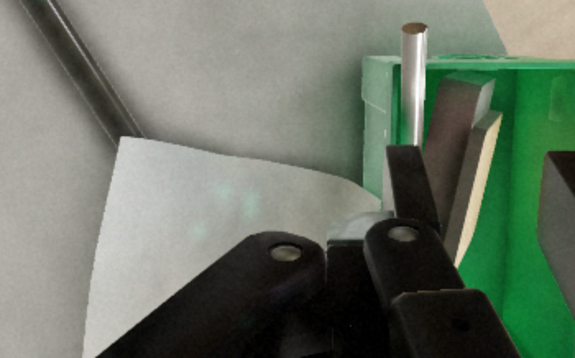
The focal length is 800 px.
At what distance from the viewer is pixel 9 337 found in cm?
35.2

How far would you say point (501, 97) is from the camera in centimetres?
34.2

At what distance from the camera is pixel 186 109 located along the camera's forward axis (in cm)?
33.2

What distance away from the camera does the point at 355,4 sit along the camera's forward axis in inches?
12.85

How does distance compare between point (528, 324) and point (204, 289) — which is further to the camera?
point (528, 324)

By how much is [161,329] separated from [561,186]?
0.09 meters

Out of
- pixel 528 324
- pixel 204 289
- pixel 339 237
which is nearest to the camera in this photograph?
pixel 204 289

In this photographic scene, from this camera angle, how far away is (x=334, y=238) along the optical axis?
0.13 meters

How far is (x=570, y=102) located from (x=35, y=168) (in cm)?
21.5

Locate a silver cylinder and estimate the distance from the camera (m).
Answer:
(413, 74), 0.263 m

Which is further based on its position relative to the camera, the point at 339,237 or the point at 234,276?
the point at 339,237

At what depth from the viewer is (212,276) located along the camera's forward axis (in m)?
0.11

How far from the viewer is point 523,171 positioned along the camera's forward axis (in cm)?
34.0

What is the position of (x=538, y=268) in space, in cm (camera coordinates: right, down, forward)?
(10.5, 3.8, 33.2)

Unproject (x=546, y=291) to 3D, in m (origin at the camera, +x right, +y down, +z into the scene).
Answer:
(0.106, 0.046, 0.326)

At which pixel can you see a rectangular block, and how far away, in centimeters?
(455, 232), 28.6 centimeters

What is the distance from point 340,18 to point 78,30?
10.6 centimetres

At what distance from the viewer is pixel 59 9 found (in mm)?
308

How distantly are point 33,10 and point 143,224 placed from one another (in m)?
0.09
